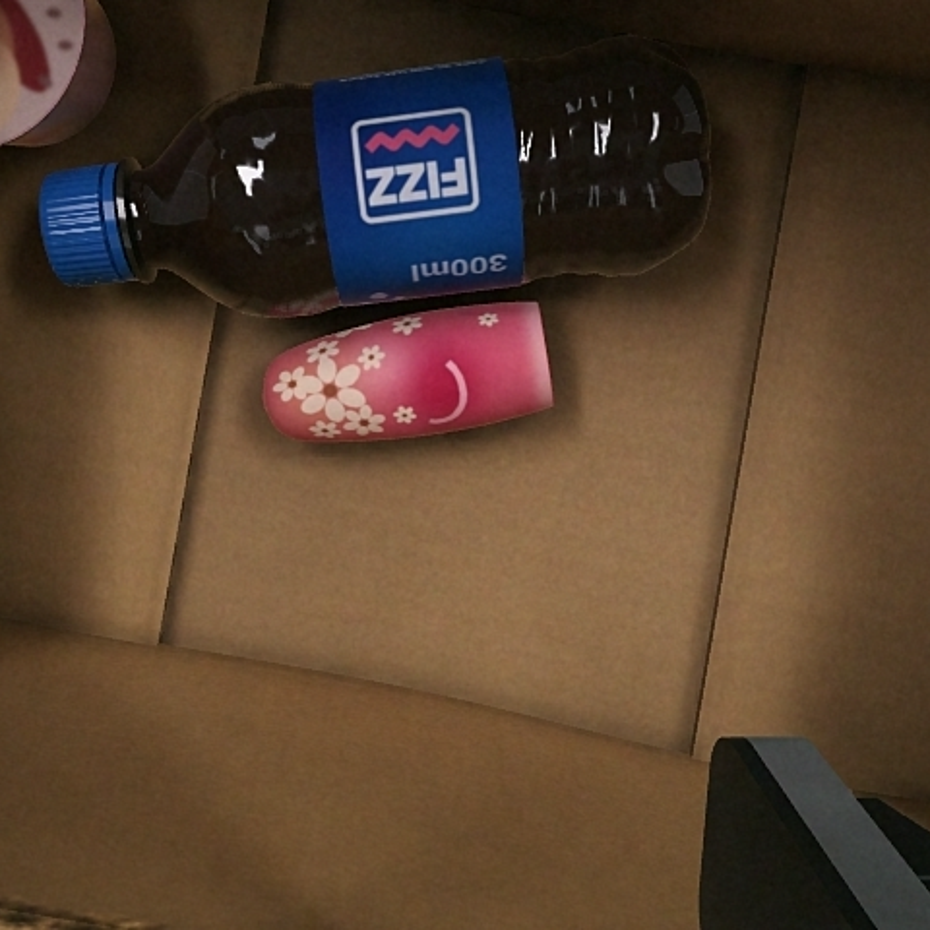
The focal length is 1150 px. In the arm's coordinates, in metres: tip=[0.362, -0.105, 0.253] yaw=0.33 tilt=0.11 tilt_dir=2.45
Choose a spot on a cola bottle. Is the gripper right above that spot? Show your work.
Cola bottle: at (433, 140)
Where the gripper would land: (390, 445)
Gap right in the picture: about 0.011 m
Gap up in the picture: about 0.079 m
Picture right, in the arm's axes = (cos(yaw), sin(yaw)) = (cos(0.33), sin(0.33)) = (0.946, 0.324)
Picture up, in the arm's axes = (-sin(yaw), cos(yaw)) = (-0.324, 0.946)
Move = gap right * picture right + gap up * picture up = 0.011 * (0.946, 0.324) + 0.079 * (-0.324, 0.946) = (-0.015, 0.078) m
Goal = tip + move = (0.362, -0.105) + (-0.015, 0.078) = (0.347, -0.027) m
Length of the move = sqrt((-0.015)^2 + 0.078^2) = 0.079 m
Lined up (within 0.02 m)? 0.079 >= 0.02, so no
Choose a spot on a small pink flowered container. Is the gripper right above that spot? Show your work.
Small pink flowered container: at (434, 378)
Where the gripper would land: (390, 445)
Gap right in the picture: about 0.013 m
Gap up in the picture: about 0.022 m
Picture right, in the arm's axes = (cos(yaw), sin(yaw)) = (cos(0.33), sin(0.33)) = (0.946, 0.324)
Picture up, in the arm's axes = (-sin(yaw), cos(yaw)) = (-0.324, 0.946)
Move = gap right * picture right + gap up * picture up = 0.013 * (0.946, 0.324) + 0.022 * (-0.324, 0.946) = (0.005, 0.025) m
Goal = tip + move = (0.362, -0.105) + (0.005, 0.025) = (0.367, -0.080) m
Length of the move = sqrt(0.005^2 + 0.025^2) = 0.025 m
Lined up (within 0.02 m)? 0.025 >= 0.02, so no
